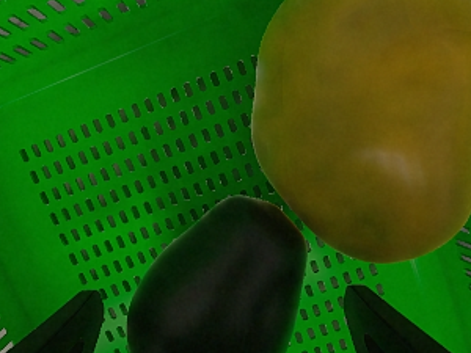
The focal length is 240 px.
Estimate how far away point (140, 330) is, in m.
0.073
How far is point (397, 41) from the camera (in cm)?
5.0
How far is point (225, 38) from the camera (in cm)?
11.0
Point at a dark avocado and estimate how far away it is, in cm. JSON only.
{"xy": [211, 333], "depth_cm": 6.7}
